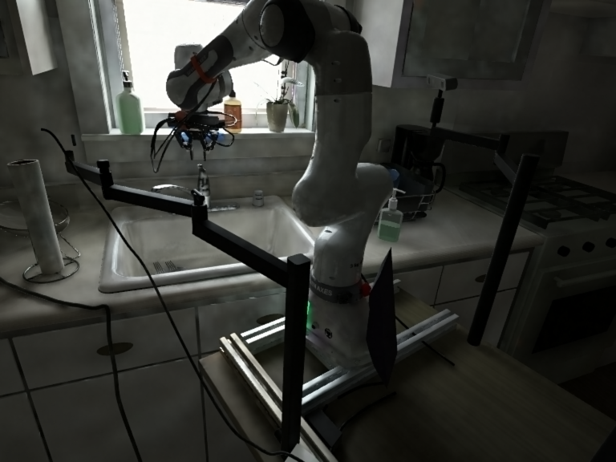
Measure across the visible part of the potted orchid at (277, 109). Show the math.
Physical size ≈ 22.7 cm
Edges: (275, 132), (283, 70)
Size in the image = √((283 - 275)² + (132 - 70)²) = 63 px
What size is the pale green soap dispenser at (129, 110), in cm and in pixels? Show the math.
Physical size ≈ 15.1 cm
Edges: (127, 87), (133, 134)
Size in the image = √((133 - 127)² + (134 - 87)²) = 47 px
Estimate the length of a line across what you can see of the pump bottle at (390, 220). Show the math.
Physical size ≈ 11.1 cm
Edges: (387, 240), (392, 208)
Size in the image = √((392 - 387)² + (240 - 208)²) = 32 px
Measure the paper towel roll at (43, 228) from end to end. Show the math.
Physical size ≈ 28.5 cm
Edges: (21, 159), (57, 271)
Size in the image = √((57 - 21)² + (271 - 159)²) = 118 px
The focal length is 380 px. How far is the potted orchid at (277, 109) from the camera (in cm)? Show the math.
Depth = focal length × physical size / size in the image = 380 × 22.7 / 63 = 136.9 cm
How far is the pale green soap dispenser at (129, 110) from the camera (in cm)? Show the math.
Depth = focal length × physical size / size in the image = 380 × 15.1 / 47 = 122.1 cm
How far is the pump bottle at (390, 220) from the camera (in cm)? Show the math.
Depth = focal length × physical size / size in the image = 380 × 11.1 / 32 = 131.8 cm
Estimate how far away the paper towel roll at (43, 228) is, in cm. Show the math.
Depth = focal length × physical size / size in the image = 380 × 28.5 / 118 = 91.8 cm
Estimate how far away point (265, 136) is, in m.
1.489
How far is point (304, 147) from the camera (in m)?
1.586
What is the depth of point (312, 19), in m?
0.678
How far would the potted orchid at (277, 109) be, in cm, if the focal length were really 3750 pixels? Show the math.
Depth = focal length × physical size / size in the image = 3750 × 22.7 / 63 = 1351.2 cm
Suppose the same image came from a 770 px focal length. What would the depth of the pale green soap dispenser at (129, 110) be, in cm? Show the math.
Depth = focal length × physical size / size in the image = 770 × 15.1 / 47 = 247.4 cm
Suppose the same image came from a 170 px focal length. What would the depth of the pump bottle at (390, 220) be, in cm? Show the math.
Depth = focal length × physical size / size in the image = 170 × 11.1 / 32 = 59.0 cm
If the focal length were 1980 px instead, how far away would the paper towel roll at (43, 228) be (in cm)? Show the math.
Depth = focal length × physical size / size in the image = 1980 × 28.5 / 118 = 478.2 cm
